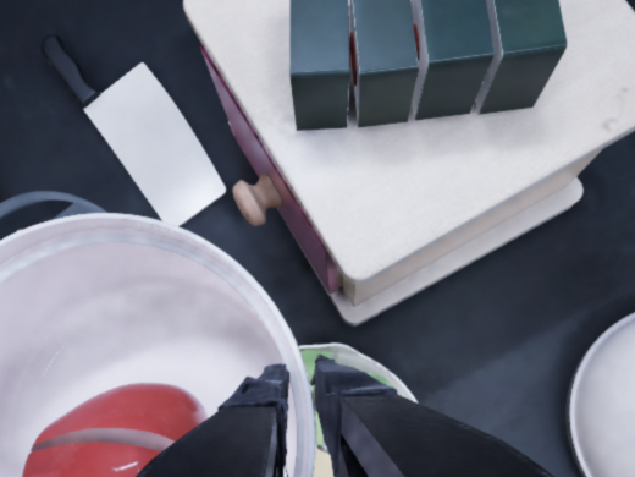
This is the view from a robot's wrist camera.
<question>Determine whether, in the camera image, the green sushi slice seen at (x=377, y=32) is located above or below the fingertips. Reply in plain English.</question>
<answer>The green sushi slice seen at (x=377, y=32) appears above the fingertips in the camera image.</answer>
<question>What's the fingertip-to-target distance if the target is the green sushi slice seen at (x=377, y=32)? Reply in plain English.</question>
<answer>Approximately 12.0 centimetres.</answer>
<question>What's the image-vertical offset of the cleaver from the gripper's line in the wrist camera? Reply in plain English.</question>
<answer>Offset is 1.4 centimetres up.</answer>
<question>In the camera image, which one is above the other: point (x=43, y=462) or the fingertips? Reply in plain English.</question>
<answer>The fingertips appear above point (x=43, y=462) in the camera image.</answer>
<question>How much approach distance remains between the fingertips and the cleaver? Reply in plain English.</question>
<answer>25.2 centimetres in the pointing direction.</answer>
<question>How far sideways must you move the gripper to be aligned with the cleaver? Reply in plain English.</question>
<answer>Should be 8.9 centimetres left.</answer>
